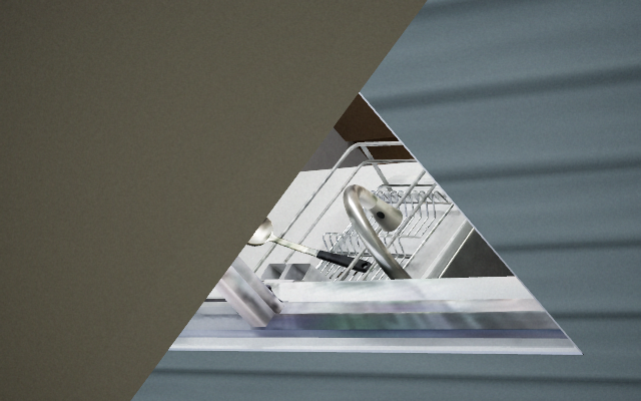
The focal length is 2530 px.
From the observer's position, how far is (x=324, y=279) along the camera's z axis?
15.677ft

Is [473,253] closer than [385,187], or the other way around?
[473,253]

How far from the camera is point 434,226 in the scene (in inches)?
189.17

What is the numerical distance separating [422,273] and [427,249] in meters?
0.072

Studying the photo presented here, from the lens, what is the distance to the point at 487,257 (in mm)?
4817

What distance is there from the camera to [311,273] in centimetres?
476.2

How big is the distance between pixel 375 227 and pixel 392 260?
802 mm

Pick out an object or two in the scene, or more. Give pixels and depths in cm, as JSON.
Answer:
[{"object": "metal dish rack", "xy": [414, 212], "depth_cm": 476.4}, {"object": "black handled serving spoon", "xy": [266, 236], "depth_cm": 496.8}, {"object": "curved spout", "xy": [351, 204], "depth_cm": 426.2}]

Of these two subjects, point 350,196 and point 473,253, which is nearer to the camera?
point 350,196

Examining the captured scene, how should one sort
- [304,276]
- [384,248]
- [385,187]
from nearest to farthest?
[384,248] < [304,276] < [385,187]

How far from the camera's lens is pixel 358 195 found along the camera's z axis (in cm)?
429.2

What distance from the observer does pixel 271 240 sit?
16.263 feet

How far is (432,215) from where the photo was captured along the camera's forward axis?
16.080ft

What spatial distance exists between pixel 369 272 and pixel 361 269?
0.135 m

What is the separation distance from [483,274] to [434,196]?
8.76 inches

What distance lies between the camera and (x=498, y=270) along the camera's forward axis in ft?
15.840

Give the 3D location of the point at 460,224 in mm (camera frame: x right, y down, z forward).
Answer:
(265, 45, 4802)

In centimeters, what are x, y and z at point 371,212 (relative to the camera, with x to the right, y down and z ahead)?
(8.8, 2.0, 441.2)
